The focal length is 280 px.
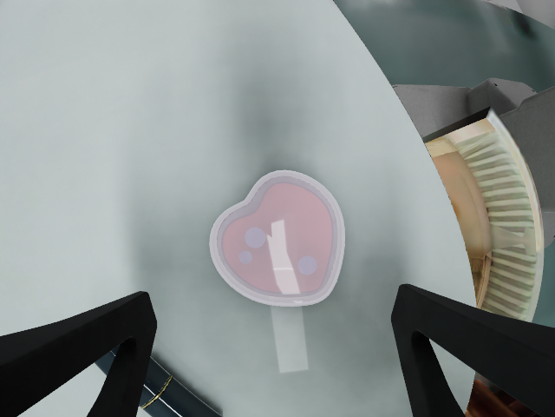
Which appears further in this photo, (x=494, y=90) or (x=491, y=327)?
(x=494, y=90)

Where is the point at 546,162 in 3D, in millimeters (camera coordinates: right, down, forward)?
(405, -69, 278)

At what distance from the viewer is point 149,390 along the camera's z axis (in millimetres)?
100

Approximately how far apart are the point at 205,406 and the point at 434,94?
0.811 m

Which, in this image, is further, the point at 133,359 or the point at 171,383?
the point at 171,383

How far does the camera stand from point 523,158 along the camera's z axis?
19.0cm

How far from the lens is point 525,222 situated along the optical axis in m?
0.202

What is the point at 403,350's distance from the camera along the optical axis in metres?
0.067

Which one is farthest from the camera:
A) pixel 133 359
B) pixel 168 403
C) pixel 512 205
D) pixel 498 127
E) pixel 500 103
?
pixel 500 103

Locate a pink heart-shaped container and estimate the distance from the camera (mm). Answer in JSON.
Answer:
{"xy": [300, 233], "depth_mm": 104}

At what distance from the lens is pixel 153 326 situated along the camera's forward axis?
7.7 cm

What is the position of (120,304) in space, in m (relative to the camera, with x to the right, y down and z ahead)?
(-0.040, 0.024, 0.061)

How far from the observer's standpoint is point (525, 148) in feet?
1.051

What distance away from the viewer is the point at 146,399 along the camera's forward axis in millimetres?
99

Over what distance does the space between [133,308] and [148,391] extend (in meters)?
0.069

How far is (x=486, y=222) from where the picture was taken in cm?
26.2

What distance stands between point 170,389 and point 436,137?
0.333 metres
